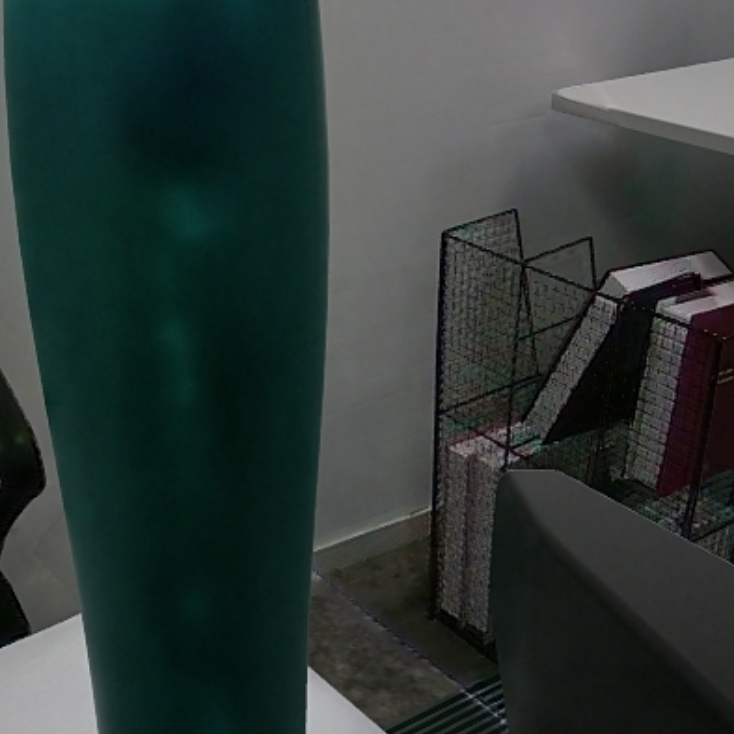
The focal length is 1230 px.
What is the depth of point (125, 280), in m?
0.09
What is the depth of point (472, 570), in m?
1.73
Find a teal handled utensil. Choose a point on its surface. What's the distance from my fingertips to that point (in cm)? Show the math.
Where the fingertips would meet: at (188, 543), depth ≈ 8.7 cm
Teal handled utensil: at (198, 172), depth ≈ 8.3 cm
Forward = object depth - fingertip depth = 8.3 - 8.7 = -0.4 cm
Right of the fingertips ≈ 0.1 cm
Down from the fingertips ≈ -2.5 cm
Straight-line distance = √(forward² + right² + down²) = √((-0.4)² + 0.1² + (-2.5)²) = 2.5 cm
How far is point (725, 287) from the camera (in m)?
1.43
